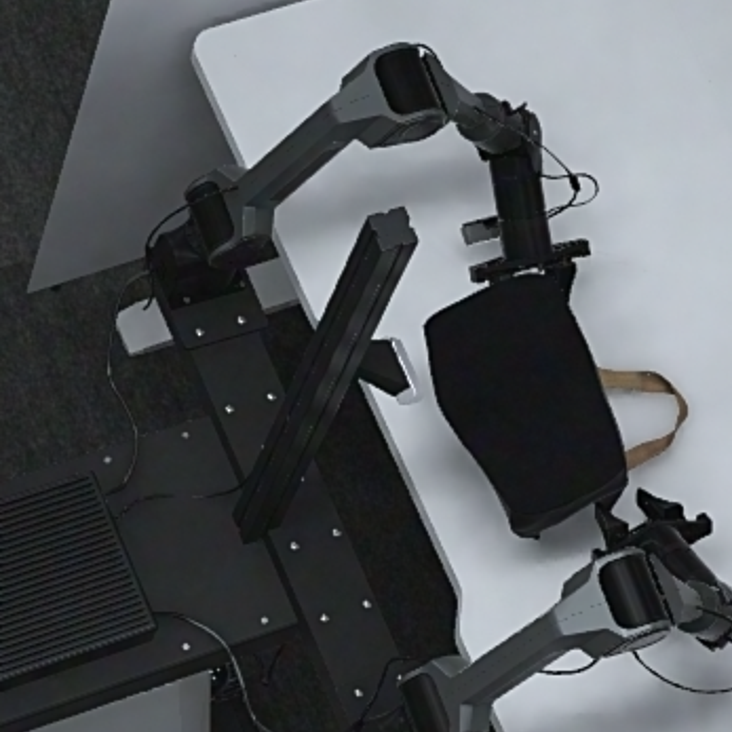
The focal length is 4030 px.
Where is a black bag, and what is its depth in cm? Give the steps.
Pixel: (547, 450)
Edges: (491, 285), (618, 498)
Apparent size = √((618 - 491)² + (498 - 285)²) = 248 px
Real size ≈ 28.1 cm
Distance = focal length × real size / apparent size = 4030 × 28.1 / 248 = 456.6 cm
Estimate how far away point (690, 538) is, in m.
4.560
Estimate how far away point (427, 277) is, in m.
4.737
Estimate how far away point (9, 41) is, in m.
5.544
